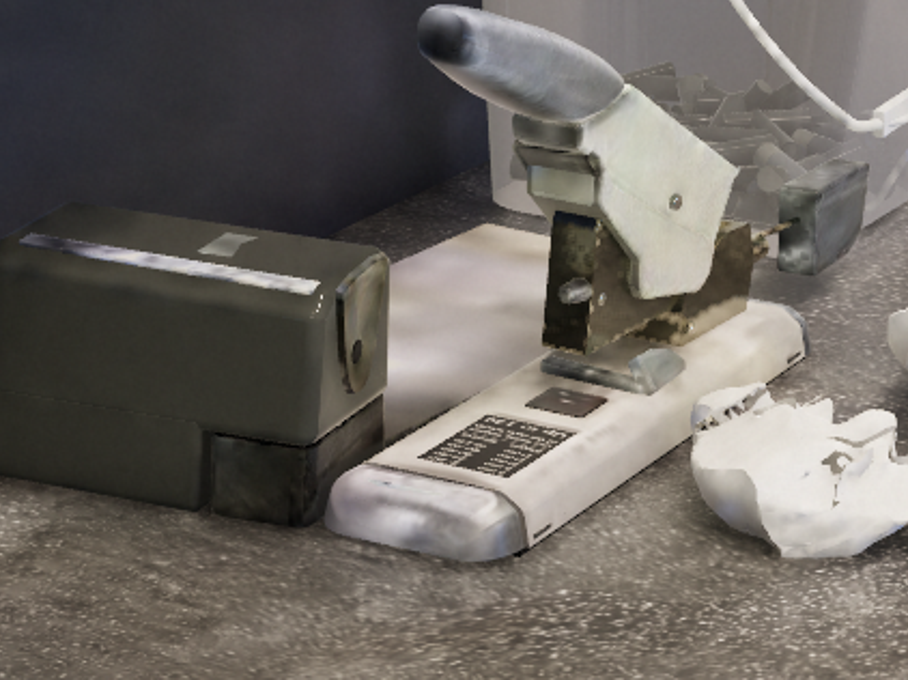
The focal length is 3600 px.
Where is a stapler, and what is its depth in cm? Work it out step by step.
Position in the image: (614, 399)
Endpoints: (563, 526), (645, 96)
Apparent size = √((645 − 563)² + (526 − 96)²) = 438 px
True size ≈ 18.7 cm
Distance from the camera = focal length × true size / apparent size = 3600 × 18.7 / 438 = 153.7 cm
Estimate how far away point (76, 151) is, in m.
1.593
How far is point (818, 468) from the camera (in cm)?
144.0
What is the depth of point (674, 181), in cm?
155.5
